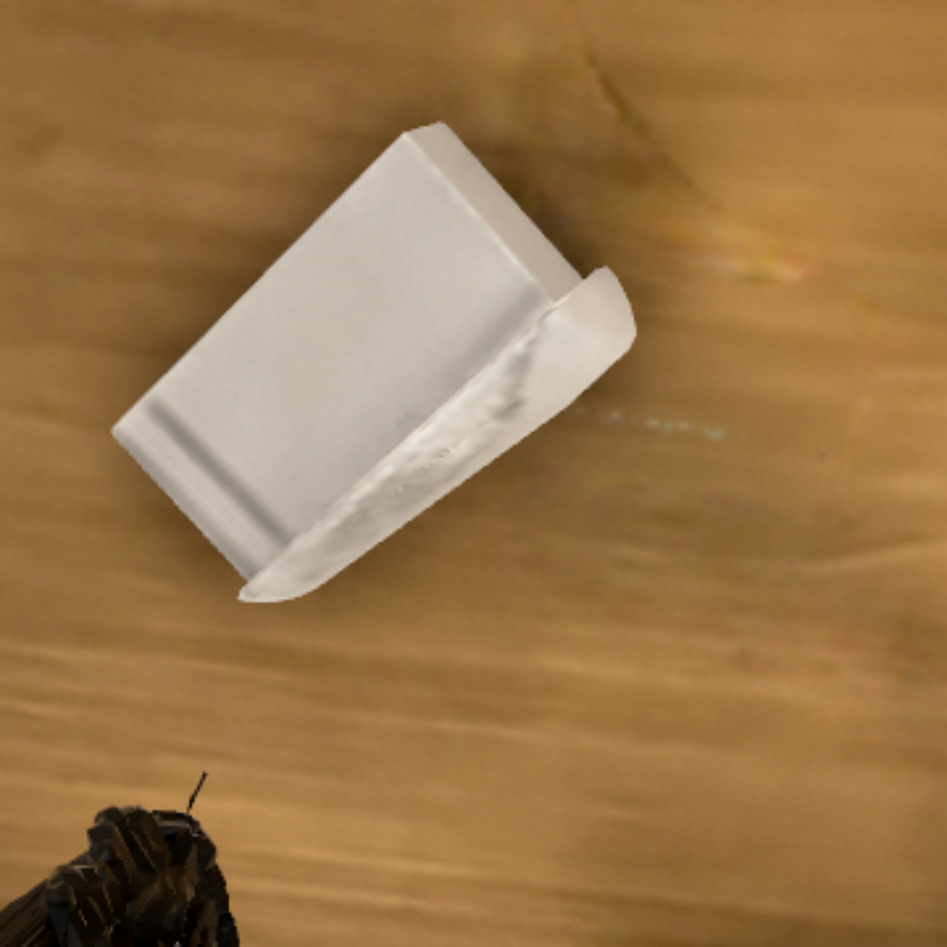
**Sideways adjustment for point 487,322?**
left: 16 mm

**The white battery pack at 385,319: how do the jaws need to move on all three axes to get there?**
left: 27 mm; up: 5 mm; forward: 78 mm

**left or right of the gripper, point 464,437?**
left

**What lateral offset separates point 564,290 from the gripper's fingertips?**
left: 8 mm

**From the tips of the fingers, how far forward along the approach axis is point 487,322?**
76 mm

